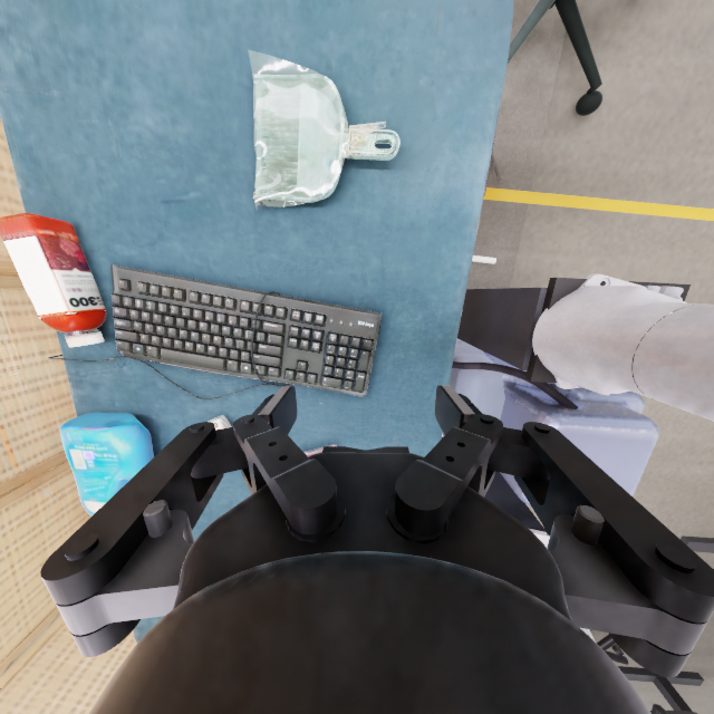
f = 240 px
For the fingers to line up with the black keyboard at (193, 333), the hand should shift 28.4 cm to the left.
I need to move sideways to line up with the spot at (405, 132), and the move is 5.4 cm to the right.
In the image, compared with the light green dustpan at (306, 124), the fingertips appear lower.
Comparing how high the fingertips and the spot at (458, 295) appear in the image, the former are lower.
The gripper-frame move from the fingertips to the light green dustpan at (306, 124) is 7.9 cm to the left, 27.0 cm up and 24.3 cm forward.
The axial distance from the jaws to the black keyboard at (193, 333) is 24.9 cm.
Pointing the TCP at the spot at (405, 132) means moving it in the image up.
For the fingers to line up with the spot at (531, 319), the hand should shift 28.0 cm to the right.
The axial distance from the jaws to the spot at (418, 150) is 27.5 cm.
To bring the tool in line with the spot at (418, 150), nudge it right.
